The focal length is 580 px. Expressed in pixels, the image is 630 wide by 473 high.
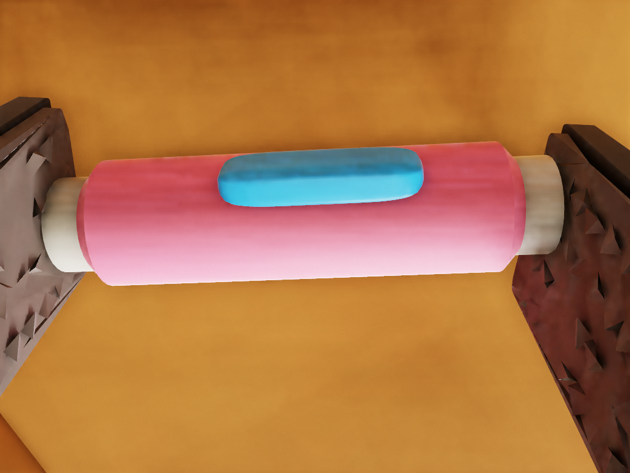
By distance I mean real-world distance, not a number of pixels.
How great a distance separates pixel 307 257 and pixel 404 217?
1.2 cm

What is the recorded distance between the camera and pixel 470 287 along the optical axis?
0.340 ft

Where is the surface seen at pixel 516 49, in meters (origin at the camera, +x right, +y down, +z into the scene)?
(0.029, -0.027, 0.083)

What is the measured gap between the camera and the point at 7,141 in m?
0.063

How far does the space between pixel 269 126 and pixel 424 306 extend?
43 mm

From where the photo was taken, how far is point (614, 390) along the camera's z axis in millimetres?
55

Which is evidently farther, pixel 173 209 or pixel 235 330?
pixel 235 330

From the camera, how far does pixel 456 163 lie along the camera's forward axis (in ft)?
0.220

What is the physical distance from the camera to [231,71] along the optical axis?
8.6 centimetres

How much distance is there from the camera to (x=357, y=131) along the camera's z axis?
90 mm

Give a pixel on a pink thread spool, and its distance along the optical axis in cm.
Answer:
(235, 193), 6.6 cm

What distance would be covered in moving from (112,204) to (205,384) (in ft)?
0.195

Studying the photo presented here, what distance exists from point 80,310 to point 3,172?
0.175ft

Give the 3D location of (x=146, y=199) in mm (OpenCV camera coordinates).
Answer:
(-20, -4, 68)

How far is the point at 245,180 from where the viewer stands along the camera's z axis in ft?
0.214

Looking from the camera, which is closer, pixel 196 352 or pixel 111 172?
pixel 111 172

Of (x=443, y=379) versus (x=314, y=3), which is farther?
(x=443, y=379)

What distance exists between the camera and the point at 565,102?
87 millimetres
